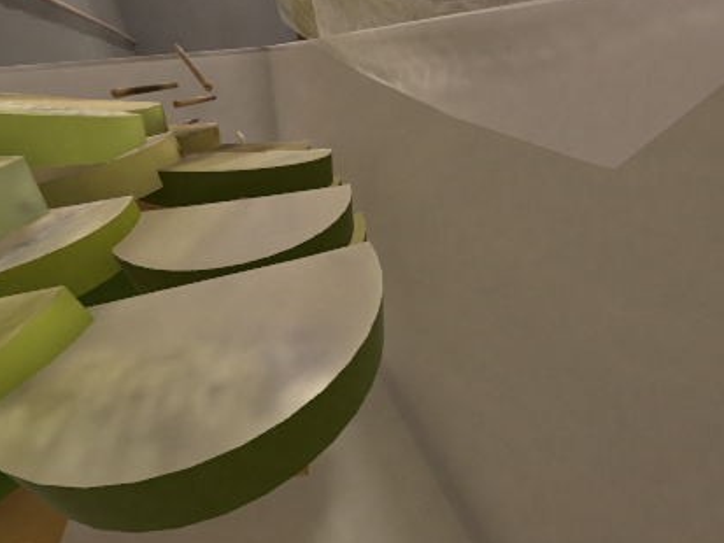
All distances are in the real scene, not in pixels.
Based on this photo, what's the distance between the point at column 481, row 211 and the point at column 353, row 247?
26 mm
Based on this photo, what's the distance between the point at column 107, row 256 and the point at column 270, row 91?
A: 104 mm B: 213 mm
B
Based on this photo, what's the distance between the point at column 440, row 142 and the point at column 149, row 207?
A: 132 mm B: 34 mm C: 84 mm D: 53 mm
C
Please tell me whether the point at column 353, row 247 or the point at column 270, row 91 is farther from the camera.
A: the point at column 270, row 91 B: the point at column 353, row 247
A
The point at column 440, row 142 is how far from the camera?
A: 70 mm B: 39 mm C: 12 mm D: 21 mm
A
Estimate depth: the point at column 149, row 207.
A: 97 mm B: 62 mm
A
